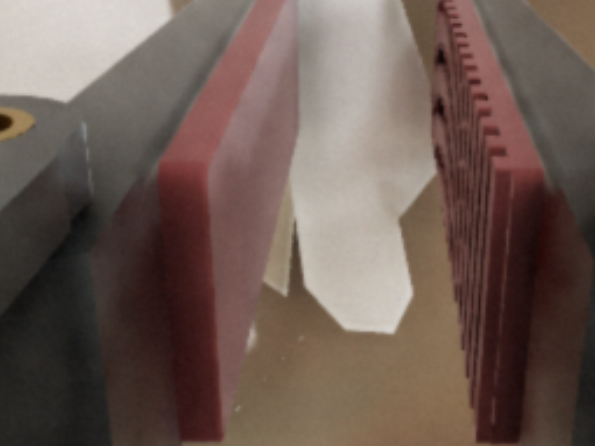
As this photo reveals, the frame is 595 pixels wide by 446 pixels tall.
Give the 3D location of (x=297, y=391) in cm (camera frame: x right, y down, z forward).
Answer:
(0.0, 3.4, 18.8)

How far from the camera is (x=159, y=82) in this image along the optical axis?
0.072 meters

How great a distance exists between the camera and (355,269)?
0.137 metres

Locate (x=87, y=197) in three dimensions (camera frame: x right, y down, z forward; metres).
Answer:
(-0.011, -0.001, 0.049)

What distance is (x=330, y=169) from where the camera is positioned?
13.0 centimetres

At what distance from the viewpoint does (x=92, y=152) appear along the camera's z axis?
5.8cm

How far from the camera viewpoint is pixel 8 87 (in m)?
0.169

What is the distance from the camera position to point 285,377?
187 mm

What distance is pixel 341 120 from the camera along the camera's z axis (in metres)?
0.127

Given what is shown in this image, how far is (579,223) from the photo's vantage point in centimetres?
4.7

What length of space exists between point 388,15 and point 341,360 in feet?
0.276

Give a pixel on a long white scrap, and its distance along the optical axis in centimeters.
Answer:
(348, 12), 12.1 centimeters

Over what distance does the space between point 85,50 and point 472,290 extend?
4.44 inches
